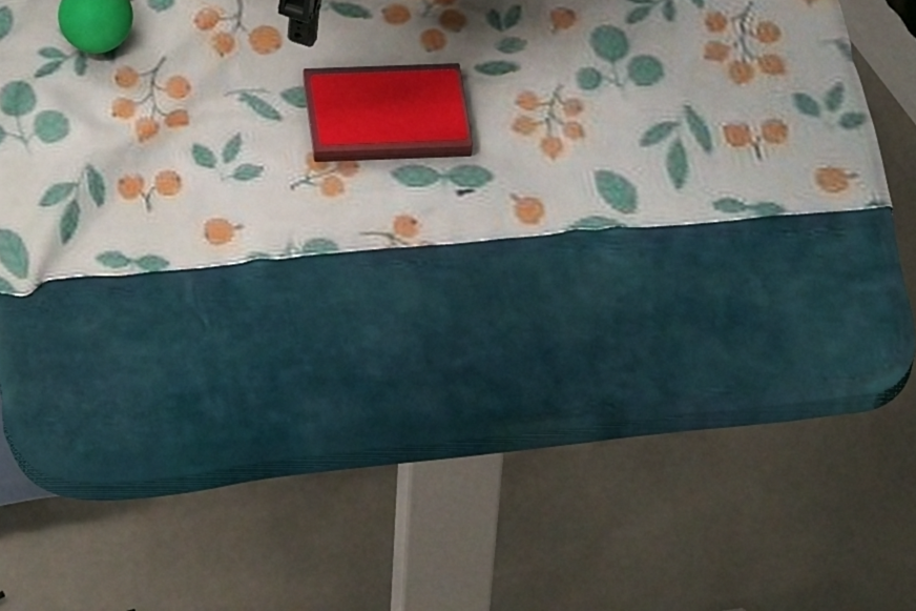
- the red rectangular box located at 378,109 depth: 3.48m
- dist the green round ball located at 89,9 to the red rectangular box located at 378,109: 0.24m
- the red rectangular box located at 378,109 maximum length: 0.13m
- camera-to-green round ball distance: 3.47m
